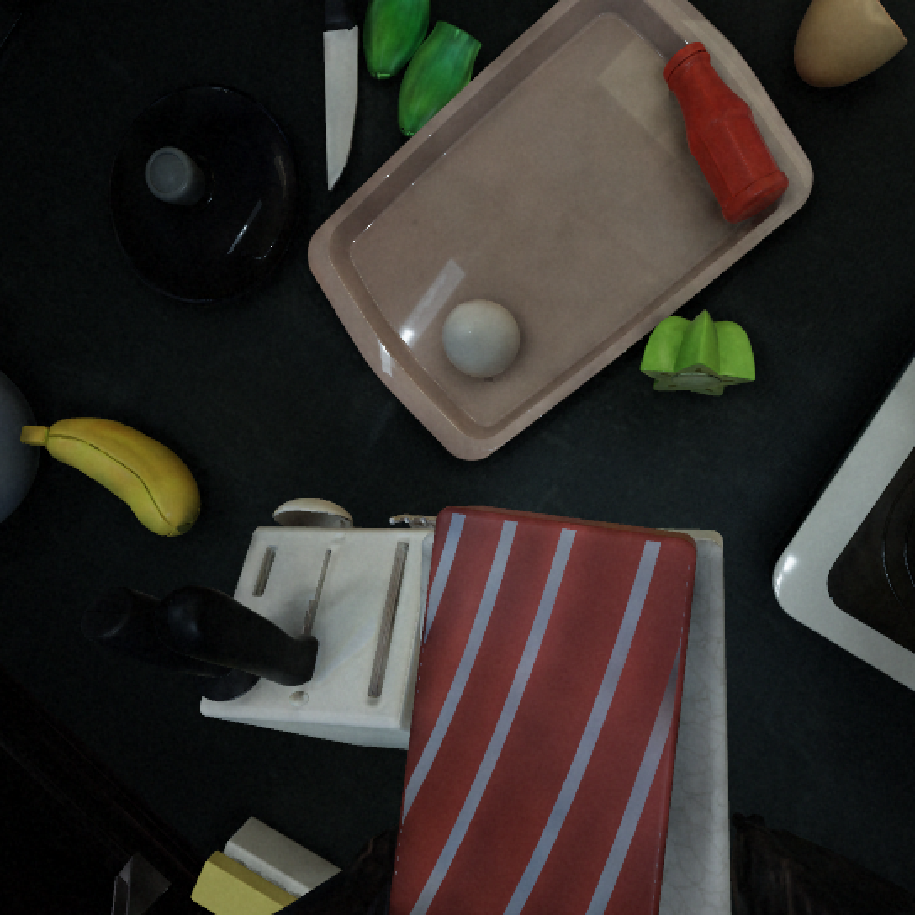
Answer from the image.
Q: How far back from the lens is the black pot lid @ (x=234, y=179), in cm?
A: 29.7 cm
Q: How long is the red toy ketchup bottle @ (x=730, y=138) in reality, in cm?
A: 7.8 cm
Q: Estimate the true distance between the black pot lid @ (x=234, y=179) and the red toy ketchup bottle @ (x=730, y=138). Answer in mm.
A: 247 mm
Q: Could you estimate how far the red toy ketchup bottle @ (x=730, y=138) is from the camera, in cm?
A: 24.5 cm
